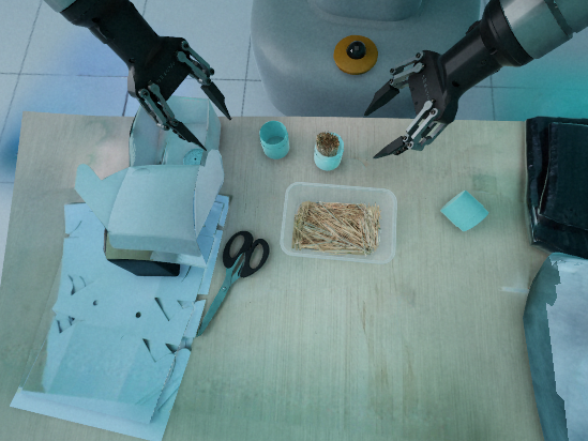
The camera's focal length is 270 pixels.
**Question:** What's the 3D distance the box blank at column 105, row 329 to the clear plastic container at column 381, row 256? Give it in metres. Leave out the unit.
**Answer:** 0.491

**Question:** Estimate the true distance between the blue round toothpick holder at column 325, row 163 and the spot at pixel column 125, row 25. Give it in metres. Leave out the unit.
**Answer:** 0.319

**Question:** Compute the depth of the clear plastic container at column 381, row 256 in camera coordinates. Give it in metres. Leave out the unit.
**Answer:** 0.445

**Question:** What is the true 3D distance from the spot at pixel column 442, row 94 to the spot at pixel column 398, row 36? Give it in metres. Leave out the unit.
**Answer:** 0.400

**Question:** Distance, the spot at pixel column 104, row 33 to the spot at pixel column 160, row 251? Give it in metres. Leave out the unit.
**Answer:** 0.257

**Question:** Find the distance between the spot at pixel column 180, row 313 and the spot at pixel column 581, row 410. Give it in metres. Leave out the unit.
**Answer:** 0.597

